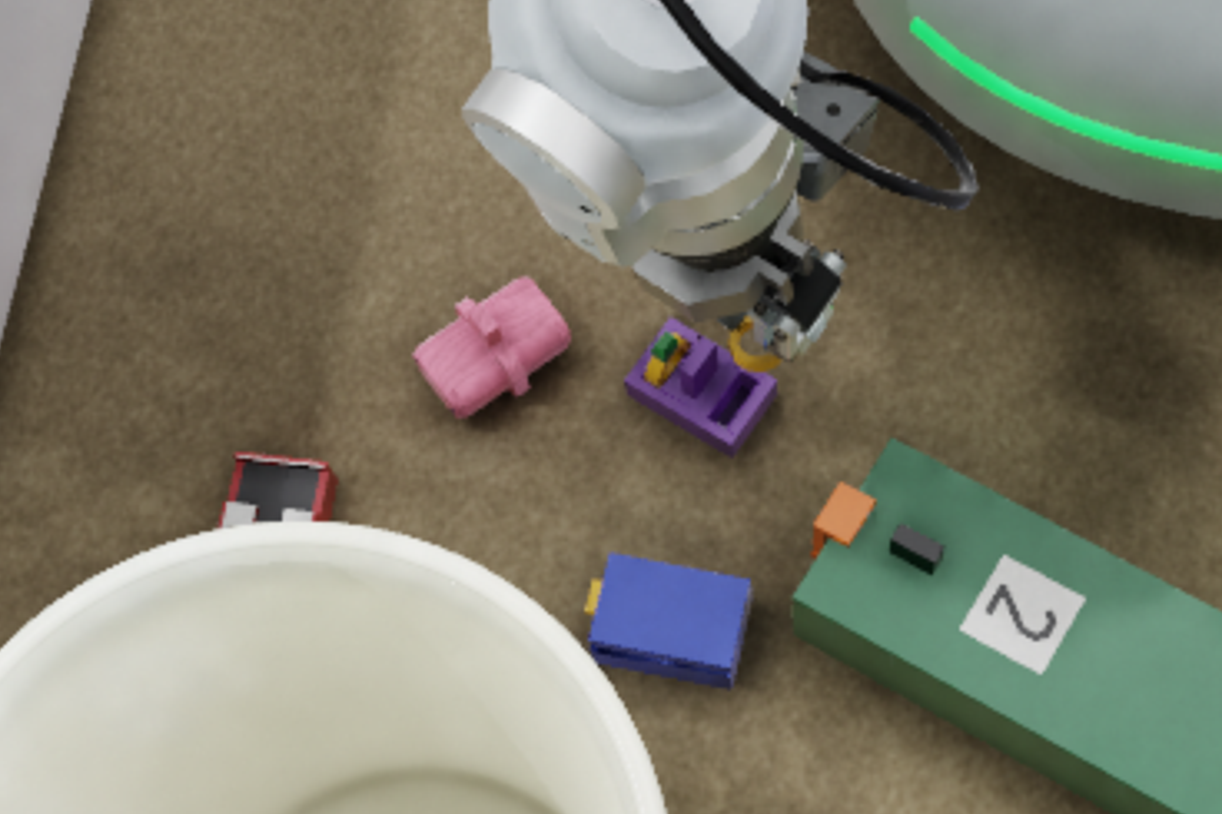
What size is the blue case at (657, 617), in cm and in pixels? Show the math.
True span ≈ 7.3 cm
Edges: (587, 604), (743, 635)
Apparent span = sqrt((743 - 587)^2 + (635 - 604)^2) = 159 px
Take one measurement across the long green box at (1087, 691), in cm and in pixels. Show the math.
True span ≈ 10.1 cm
Edges: (1042, 776), (1149, 575)
Apparent span = sqrt((1149 - 1042)^2 + (776 - 575)^2) = 228 px
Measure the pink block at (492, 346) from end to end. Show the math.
True span ≈ 6.9 cm
Edges: (436, 391), (548, 302)
Apparent span = sqrt((548 - 436)^2 + (391 - 302)^2) = 143 px
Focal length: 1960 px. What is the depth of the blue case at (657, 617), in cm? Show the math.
Distance = focal length * true span / apparent span = 1960 * 7.3 / 159 = 90.0 cm
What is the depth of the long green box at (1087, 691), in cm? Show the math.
Distance = focal length * true span / apparent span = 1960 * 10.1 / 228 = 86.8 cm
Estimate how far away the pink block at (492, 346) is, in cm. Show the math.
Distance = focal length * true span / apparent span = 1960 * 6.9 / 143 = 94.6 cm
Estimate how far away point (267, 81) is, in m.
1.024
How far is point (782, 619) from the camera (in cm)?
91.6
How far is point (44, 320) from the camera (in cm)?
99.2
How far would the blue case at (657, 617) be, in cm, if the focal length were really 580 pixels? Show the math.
Distance = focal length * true span / apparent span = 580 * 7.3 / 159 = 26.6 cm
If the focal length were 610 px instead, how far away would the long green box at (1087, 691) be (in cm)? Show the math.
Distance = focal length * true span / apparent span = 610 * 10.1 / 228 = 27.0 cm
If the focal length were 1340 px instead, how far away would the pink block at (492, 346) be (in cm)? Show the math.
Distance = focal length * true span / apparent span = 1340 * 6.9 / 143 = 64.7 cm
